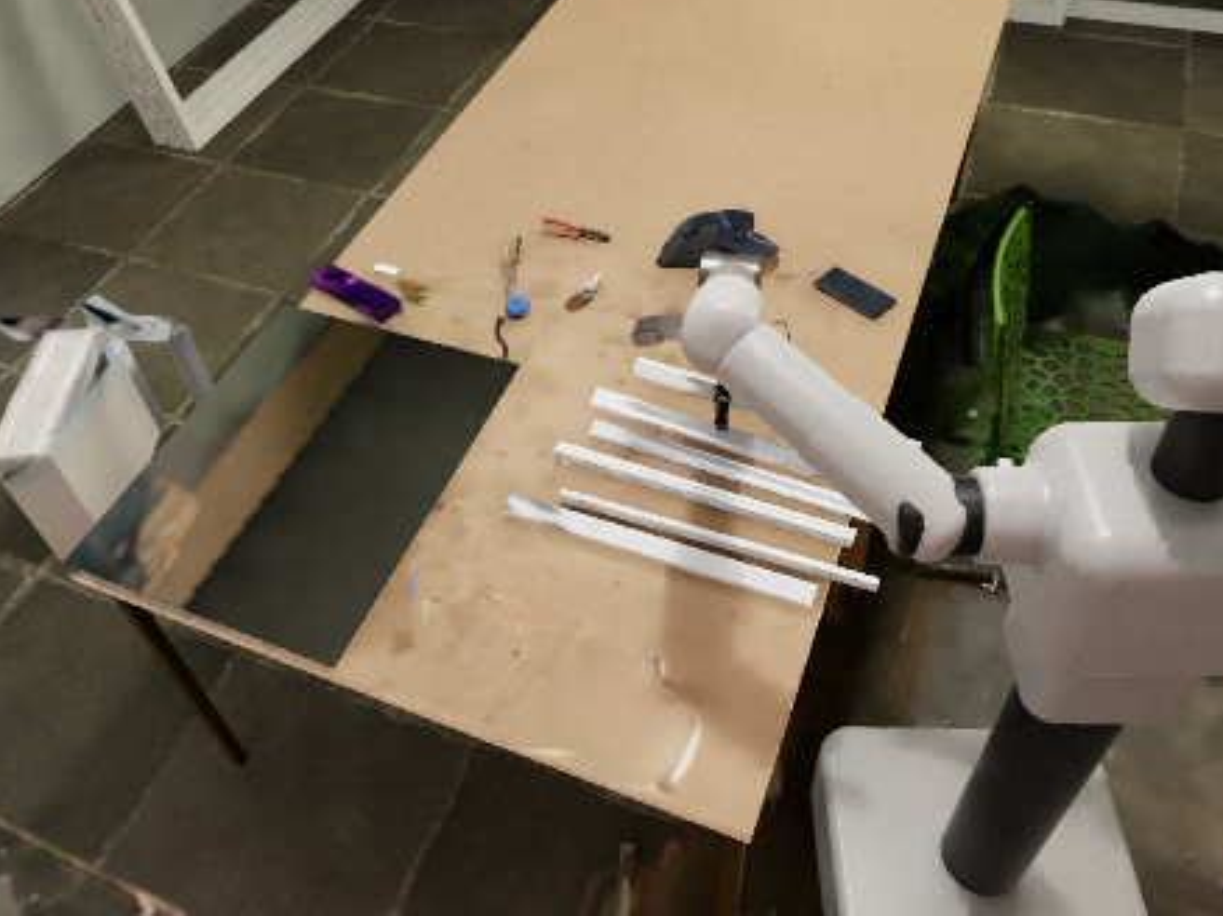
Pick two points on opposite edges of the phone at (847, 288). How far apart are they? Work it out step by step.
Actual size ≈ 13.8 cm
Opposite edges: (824, 276), (887, 311)
Apparent size = √((887 − 824)² + (311 − 276)²) = 72 px
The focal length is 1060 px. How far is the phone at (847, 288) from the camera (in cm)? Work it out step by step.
Depth = focal length × actual size / apparent size = 1060 × 13.8 / 72 = 203.2 cm
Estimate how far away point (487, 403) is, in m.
1.846
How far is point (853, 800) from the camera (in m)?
1.813
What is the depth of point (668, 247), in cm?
203.9
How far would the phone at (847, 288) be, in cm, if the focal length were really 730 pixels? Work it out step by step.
Depth = focal length × actual size / apparent size = 730 × 13.8 / 72 = 139.9 cm
